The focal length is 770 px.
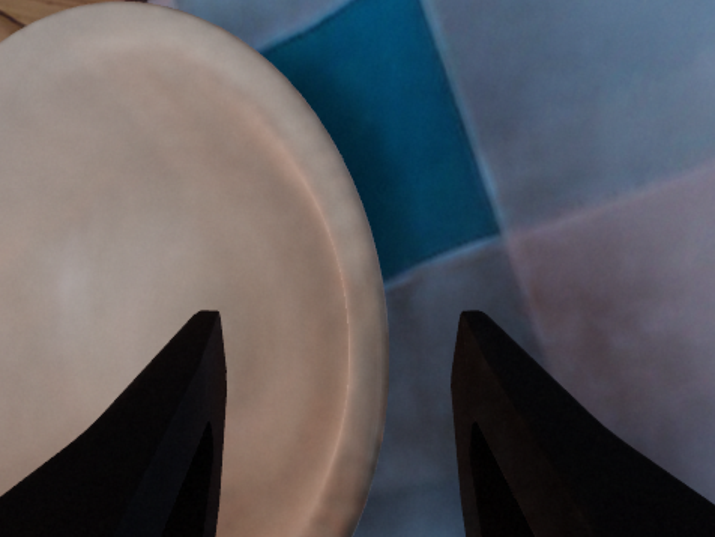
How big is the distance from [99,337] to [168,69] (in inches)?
2.73

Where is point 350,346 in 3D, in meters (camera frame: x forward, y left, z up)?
(0.109, 0.001, -0.011)

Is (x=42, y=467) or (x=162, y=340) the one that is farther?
(x=162, y=340)

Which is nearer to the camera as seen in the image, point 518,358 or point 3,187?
point 518,358

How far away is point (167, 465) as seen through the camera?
7.2cm

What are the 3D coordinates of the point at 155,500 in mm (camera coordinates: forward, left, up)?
(68, 18, -21)

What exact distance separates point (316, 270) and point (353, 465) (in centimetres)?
4.8

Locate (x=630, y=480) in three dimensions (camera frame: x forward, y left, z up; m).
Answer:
(0.064, -0.022, -0.017)

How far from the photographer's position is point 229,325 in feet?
0.52

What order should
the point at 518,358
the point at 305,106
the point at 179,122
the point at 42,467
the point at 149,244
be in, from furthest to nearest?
the point at 149,244
the point at 179,122
the point at 305,106
the point at 518,358
the point at 42,467

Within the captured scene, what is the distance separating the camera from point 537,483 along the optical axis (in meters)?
0.07

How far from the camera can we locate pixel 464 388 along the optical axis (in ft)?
0.33

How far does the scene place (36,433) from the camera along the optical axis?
163 mm

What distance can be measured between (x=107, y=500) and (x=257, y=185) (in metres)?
0.10

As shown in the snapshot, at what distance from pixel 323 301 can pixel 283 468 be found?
0.03 metres

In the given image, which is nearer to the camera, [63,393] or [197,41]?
[197,41]

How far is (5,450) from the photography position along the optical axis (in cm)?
15.8

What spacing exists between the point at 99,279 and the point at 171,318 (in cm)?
2.0

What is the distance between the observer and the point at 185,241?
0.16m

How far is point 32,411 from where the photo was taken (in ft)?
0.54

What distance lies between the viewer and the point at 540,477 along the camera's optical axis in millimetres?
70

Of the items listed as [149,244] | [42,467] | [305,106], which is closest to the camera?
[42,467]

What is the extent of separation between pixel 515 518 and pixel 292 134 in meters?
0.06
